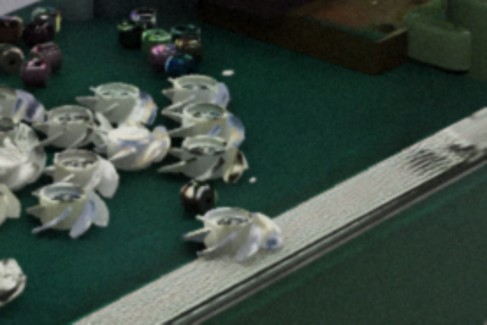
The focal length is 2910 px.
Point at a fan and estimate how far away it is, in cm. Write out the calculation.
Position in the image: (224, 232)
Edges: (200, 229), (281, 243)
Apparent span = √((281 − 200)² + (243 − 229)²) = 82 px
True span ≈ 4.7 cm
Depth = focal length × true span / apparent span = 2910 × 4.7 / 82 = 166.8 cm
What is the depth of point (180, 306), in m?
1.56
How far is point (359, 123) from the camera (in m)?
1.82
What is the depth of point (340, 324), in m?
1.56
